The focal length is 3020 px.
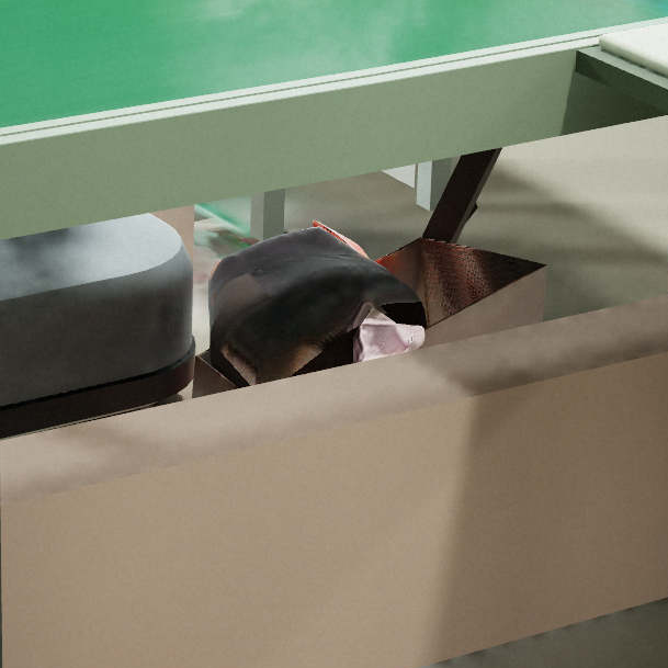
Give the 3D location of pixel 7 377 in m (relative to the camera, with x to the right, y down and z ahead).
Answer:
(-0.433, 0.058, 4.007)

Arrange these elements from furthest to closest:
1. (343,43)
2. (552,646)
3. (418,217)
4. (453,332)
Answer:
(418,217)
(453,332)
(552,646)
(343,43)

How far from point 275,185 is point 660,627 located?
887 millimetres

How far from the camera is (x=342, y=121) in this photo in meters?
3.19

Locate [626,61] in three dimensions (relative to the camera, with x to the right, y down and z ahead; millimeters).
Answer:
(318, -296, 3293)

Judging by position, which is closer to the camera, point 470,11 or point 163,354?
point 470,11

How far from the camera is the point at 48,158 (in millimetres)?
3006

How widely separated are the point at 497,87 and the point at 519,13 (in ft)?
0.65

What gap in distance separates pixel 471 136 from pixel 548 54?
127mm

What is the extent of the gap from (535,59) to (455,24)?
14.3 centimetres

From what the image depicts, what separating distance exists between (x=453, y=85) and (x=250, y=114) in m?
0.26

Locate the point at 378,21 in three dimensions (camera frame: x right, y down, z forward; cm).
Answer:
(5.1, -35.3, 341.6)

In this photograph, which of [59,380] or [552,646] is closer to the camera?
[552,646]

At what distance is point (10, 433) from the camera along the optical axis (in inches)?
158.84

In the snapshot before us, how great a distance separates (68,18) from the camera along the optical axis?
3.39 meters

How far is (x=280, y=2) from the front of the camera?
3476 mm

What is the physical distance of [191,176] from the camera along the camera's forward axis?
3.11 metres

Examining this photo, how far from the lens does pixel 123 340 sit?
161.24 inches

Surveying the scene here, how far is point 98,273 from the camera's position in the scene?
406.2 cm

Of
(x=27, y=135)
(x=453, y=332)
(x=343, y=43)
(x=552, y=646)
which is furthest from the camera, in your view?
(x=453, y=332)

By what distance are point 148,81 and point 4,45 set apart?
0.20 m

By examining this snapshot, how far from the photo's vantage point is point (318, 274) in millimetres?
4013

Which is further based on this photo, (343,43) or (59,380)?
(59,380)
